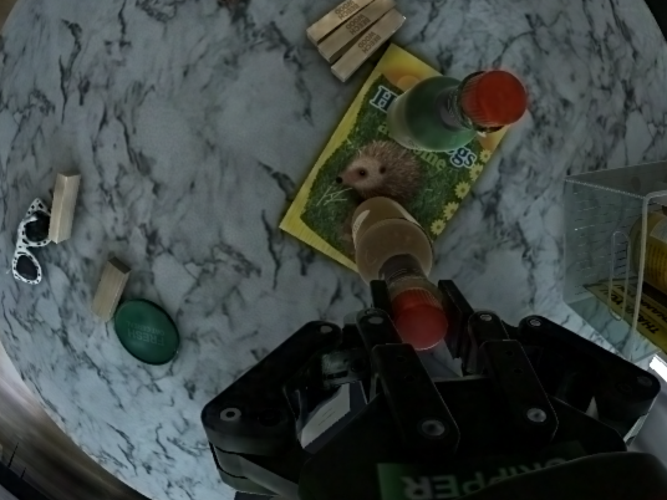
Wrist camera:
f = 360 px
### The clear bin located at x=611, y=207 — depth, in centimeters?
Looks like 23.2 cm.

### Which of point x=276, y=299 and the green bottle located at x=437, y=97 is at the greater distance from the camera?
It would be point x=276, y=299.

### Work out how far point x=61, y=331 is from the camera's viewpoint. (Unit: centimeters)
That's 37.5 cm.

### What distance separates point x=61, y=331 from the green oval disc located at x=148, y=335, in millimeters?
Roughly 152 mm.

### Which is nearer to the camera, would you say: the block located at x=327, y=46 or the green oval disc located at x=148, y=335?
The block sits closer.

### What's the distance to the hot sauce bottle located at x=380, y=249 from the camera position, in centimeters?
I'd estimate 20.2 cm.

